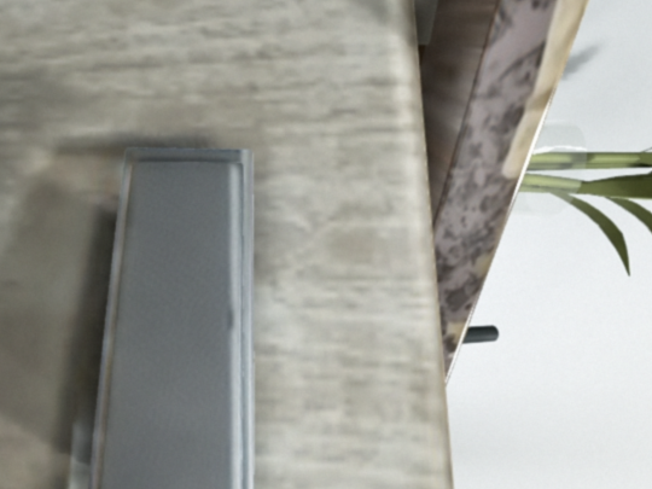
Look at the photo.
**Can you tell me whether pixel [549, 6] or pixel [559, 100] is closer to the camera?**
pixel [549, 6]

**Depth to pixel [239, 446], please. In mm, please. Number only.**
61

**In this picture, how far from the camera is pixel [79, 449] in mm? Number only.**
74

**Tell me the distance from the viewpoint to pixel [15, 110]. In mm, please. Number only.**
92

